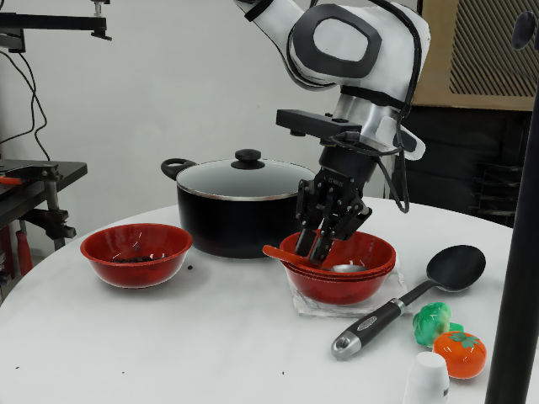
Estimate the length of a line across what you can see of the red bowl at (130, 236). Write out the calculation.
True span ~ 14.2 cm
Edges: (84, 255), (186, 255)
Apparent span = 186 - 84 = 102 px
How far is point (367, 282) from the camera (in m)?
0.734
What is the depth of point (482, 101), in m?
1.163
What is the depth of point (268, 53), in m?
1.988
